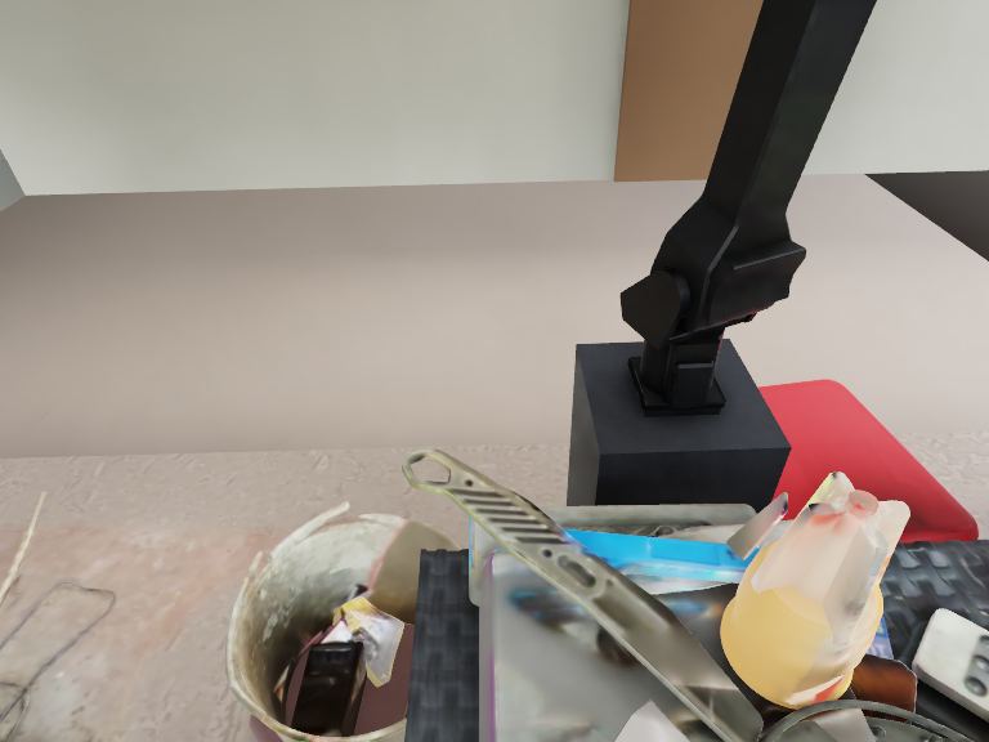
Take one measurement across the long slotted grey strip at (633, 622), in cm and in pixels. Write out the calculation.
Actual size ~ 17.4 cm
Edge pixels: (421, 450), (762, 727)
Apparent size = sqrt((762 - 421)**2 + (727 - 450)**2) = 439 px
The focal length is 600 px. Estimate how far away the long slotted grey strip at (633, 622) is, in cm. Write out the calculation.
Depth = focal length * actual size / apparent size = 600 * 17.4 / 439 = 23.8 cm
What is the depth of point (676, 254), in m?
0.388
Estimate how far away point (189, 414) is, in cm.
153.9
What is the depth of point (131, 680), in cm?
100.5
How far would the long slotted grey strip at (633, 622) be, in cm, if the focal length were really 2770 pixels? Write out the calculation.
Depth = focal length * actual size / apparent size = 2770 * 17.4 / 439 = 109.8 cm
